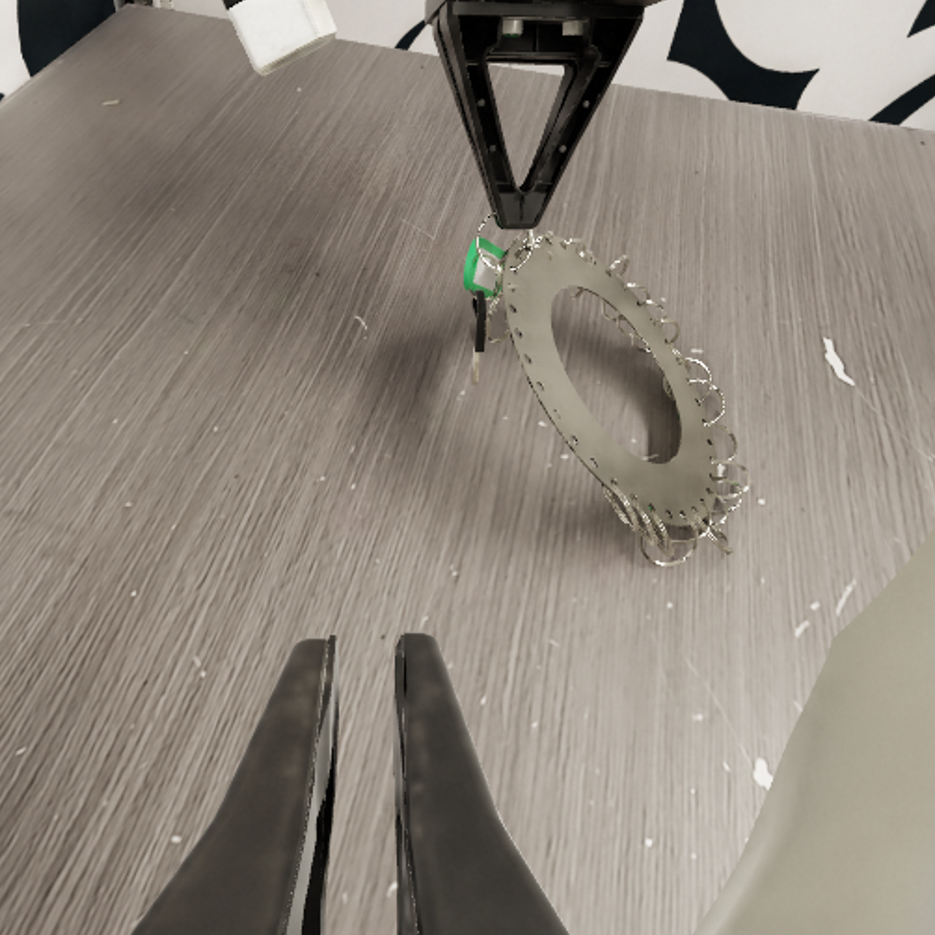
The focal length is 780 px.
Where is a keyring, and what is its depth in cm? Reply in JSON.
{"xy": [535, 287], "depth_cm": 31.4}
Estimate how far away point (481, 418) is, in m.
0.371
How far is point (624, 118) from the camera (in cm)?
56.7
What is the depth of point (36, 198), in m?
0.474
